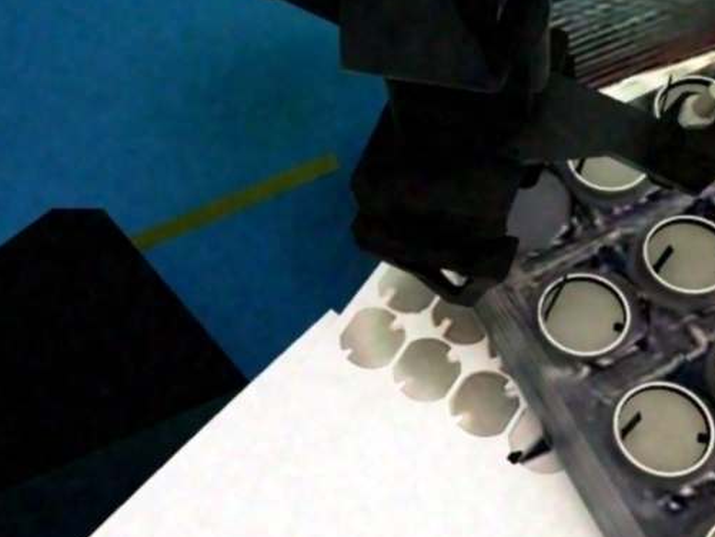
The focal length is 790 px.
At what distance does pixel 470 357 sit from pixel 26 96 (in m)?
1.561

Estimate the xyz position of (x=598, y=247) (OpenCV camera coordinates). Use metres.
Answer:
(0.134, -0.011, 0.435)

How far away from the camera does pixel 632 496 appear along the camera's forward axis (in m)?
0.371

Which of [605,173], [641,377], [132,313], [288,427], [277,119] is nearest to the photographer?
[641,377]

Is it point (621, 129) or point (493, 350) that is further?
point (493, 350)

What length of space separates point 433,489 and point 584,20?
0.524 metres

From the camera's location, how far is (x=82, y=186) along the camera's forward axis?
163.0 centimetres

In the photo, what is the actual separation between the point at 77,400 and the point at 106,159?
667mm

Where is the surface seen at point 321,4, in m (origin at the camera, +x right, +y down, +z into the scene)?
(-0.012, -0.087, 0.268)

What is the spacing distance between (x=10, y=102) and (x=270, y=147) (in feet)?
2.008

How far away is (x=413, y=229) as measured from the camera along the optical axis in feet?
1.075

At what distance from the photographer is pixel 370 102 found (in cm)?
163.0

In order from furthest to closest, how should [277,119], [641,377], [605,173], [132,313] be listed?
[277,119], [132,313], [605,173], [641,377]

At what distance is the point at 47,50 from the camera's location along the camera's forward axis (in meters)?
1.824

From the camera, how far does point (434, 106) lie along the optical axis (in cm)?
28.9

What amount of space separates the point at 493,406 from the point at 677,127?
0.238 m

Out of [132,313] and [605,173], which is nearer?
[605,173]

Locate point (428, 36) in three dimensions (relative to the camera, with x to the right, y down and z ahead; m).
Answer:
(0.022, -0.072, 0.249)

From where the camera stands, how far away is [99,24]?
184.0 cm

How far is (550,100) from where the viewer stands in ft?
1.035

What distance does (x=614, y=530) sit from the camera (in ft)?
1.330

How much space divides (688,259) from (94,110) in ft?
5.019
